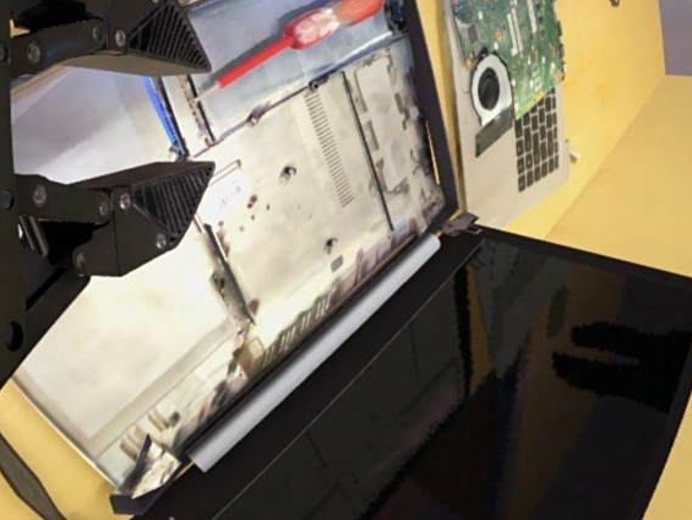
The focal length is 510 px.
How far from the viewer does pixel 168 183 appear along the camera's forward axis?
15.8 cm

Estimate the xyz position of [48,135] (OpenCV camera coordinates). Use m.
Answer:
(-0.139, -0.055, 0.205)

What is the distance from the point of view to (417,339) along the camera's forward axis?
34.0cm

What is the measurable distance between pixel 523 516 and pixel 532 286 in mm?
178

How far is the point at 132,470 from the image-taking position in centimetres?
26.6

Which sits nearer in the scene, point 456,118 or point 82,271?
point 82,271

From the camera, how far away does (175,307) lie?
0.273 m

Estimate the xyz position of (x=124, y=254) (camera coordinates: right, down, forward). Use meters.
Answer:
(-0.061, -0.001, 0.132)

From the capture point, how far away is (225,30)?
10.20 inches

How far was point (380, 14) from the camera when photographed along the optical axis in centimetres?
33.8

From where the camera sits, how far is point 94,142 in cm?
22.3

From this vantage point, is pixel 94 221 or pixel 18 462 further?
pixel 18 462

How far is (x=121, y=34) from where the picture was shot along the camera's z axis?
0.392ft

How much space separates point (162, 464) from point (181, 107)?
201 mm

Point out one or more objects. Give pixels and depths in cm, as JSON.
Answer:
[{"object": "silver keyboard top case", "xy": [532, 179], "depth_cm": 53.1}, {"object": "red screwdriver", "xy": [352, 10], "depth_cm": 29.5}, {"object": "green motherboard", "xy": [530, 47], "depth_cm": 47.4}]

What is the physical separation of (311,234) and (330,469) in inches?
5.84

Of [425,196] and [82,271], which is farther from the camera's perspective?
[425,196]

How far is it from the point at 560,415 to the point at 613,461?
0.043 m
